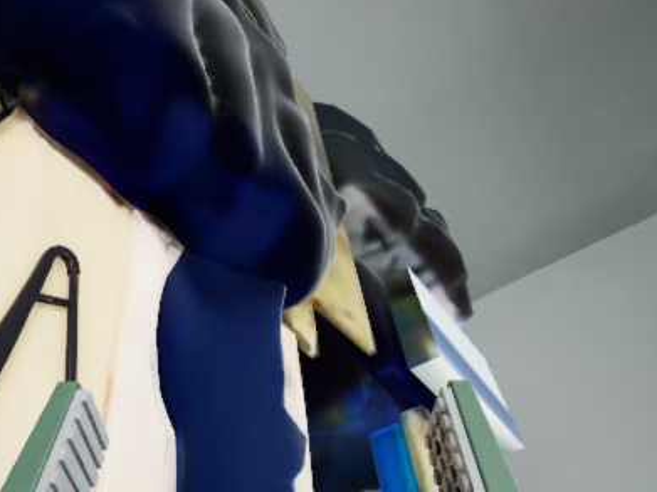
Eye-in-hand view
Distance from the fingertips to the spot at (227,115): 42.6cm.
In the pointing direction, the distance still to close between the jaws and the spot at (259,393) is 19.8cm.
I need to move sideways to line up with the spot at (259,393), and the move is 2.0cm left.
